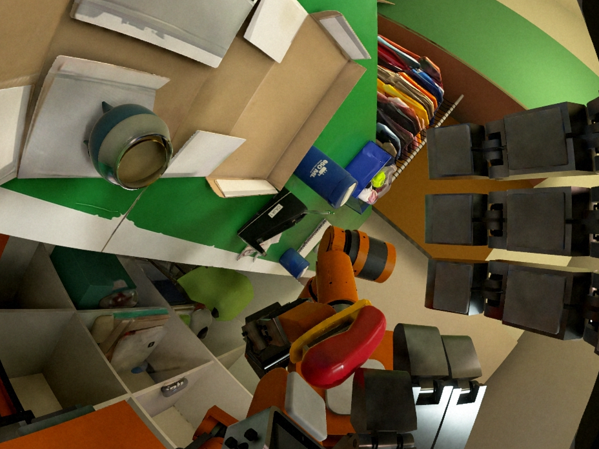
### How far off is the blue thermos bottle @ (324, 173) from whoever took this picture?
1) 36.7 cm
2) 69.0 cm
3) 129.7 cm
2) 69.0 cm

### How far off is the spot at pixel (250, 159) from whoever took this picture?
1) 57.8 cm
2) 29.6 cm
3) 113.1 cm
1) 57.8 cm

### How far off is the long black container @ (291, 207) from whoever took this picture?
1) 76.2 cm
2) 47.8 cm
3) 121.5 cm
1) 76.2 cm

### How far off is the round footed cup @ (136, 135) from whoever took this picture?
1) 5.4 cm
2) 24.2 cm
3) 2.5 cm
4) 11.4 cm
2) 24.2 cm

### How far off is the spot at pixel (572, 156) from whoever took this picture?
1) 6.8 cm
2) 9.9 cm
2) 9.9 cm

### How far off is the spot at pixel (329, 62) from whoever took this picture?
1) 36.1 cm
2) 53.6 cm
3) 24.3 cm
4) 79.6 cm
2) 53.6 cm

